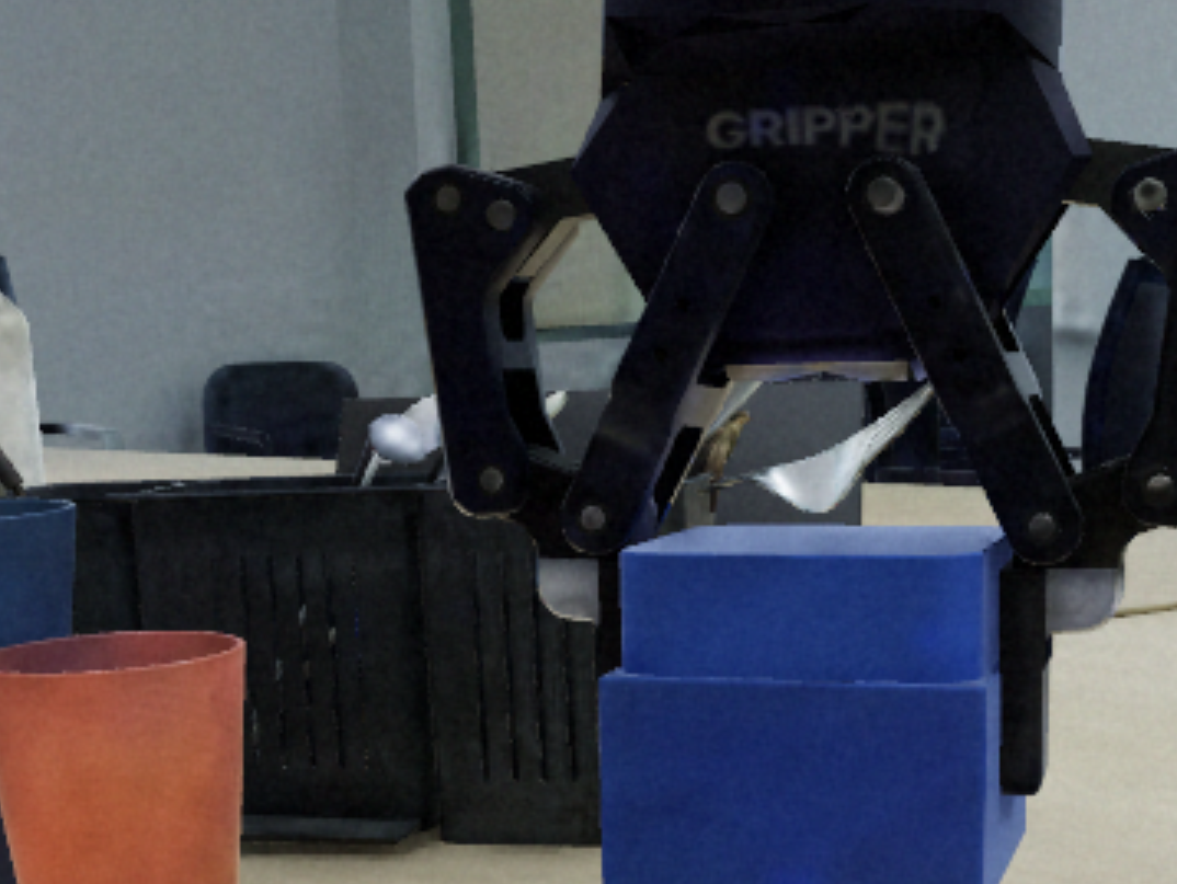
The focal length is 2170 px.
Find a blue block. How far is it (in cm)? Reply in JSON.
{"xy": [718, 764], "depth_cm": 34.8}
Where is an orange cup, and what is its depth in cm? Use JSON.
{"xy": [120, 813], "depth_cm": 57.4}
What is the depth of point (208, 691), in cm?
58.1
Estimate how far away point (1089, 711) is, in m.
0.89
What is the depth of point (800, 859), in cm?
34.7
